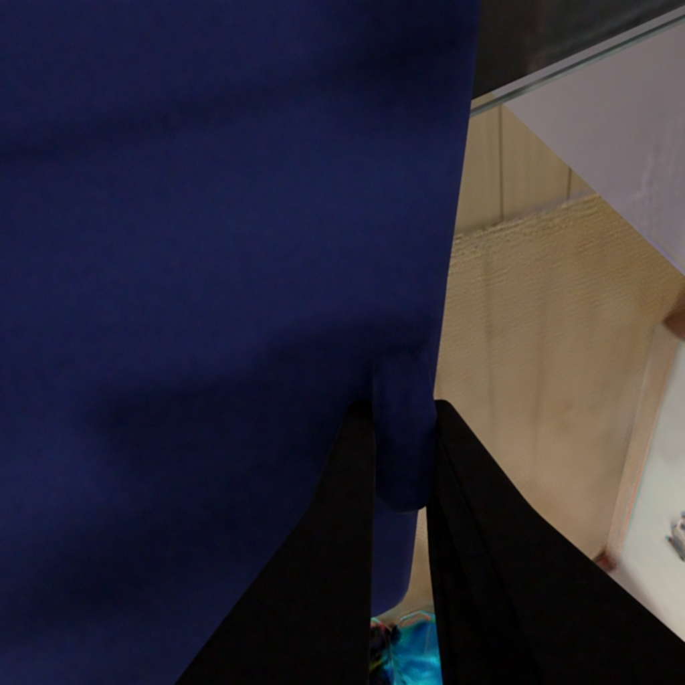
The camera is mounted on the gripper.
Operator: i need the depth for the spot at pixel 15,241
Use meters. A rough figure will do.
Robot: about 0.07 meters
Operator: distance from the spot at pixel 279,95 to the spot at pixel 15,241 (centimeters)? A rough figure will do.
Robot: about 3 centimeters
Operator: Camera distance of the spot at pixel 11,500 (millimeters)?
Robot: about 103 millimeters
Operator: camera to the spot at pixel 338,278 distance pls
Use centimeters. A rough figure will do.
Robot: about 9 centimeters
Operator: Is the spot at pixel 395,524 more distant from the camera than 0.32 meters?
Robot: no
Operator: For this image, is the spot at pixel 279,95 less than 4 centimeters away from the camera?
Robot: no
